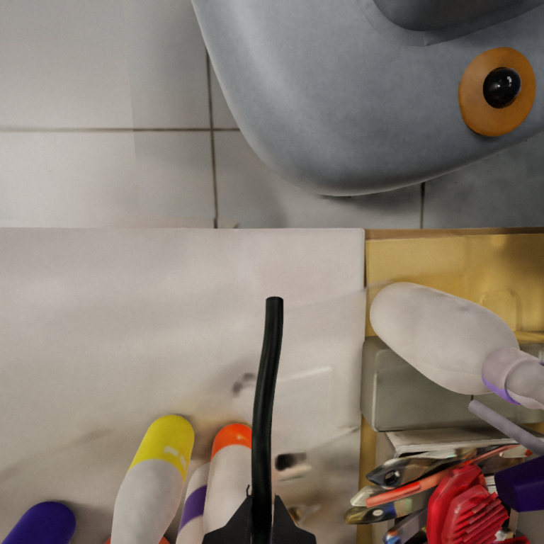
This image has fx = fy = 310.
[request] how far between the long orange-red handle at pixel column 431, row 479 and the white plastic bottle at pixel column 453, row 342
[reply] 16.7 centimetres
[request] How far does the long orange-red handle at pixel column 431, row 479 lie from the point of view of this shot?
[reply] 29.0 centimetres
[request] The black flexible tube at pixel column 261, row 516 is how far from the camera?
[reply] 11.3 centimetres
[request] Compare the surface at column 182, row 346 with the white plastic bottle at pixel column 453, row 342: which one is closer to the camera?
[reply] the white plastic bottle at pixel column 453, row 342
